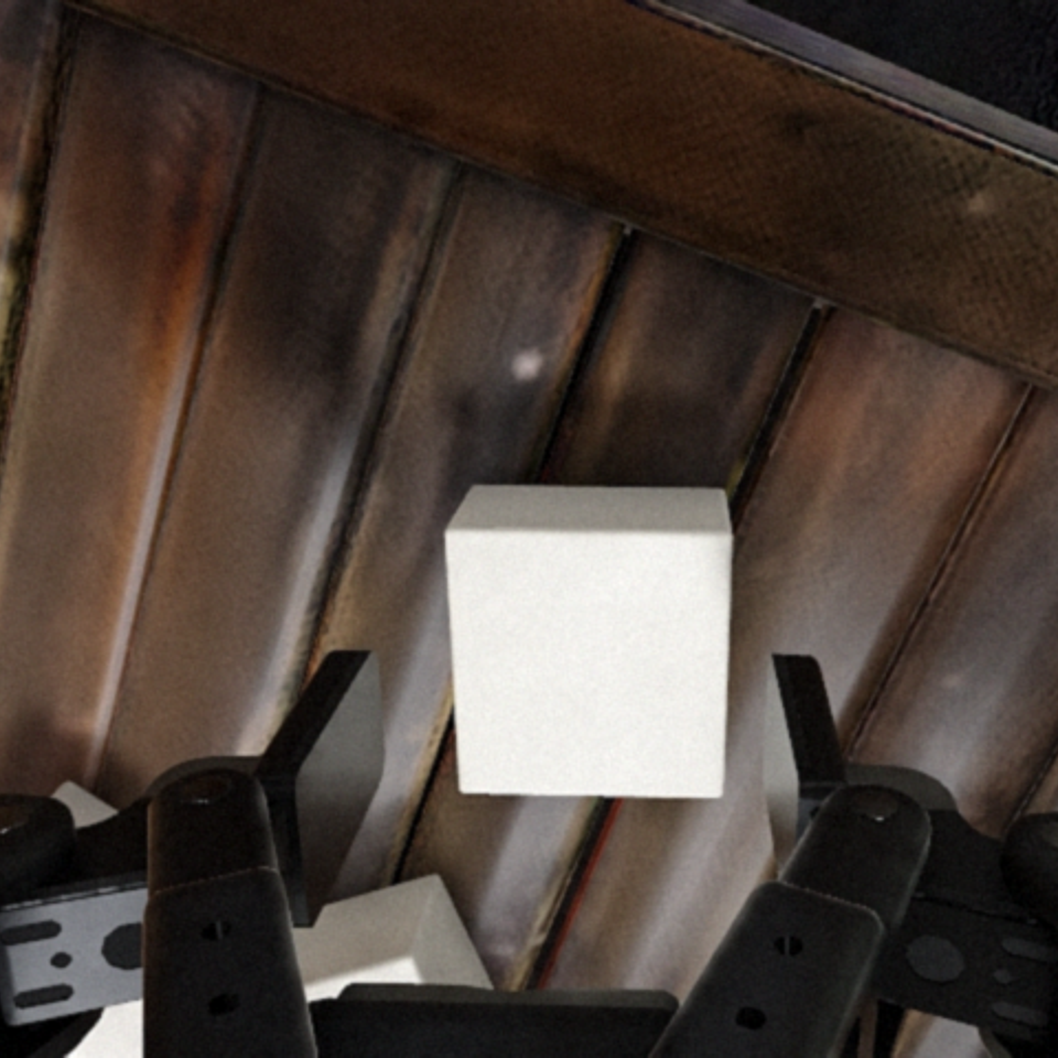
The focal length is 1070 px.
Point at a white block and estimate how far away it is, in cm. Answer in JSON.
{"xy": [611, 679], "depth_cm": 18.0}
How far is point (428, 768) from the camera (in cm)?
22.0
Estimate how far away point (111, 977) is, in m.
0.114
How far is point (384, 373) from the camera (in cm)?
19.3
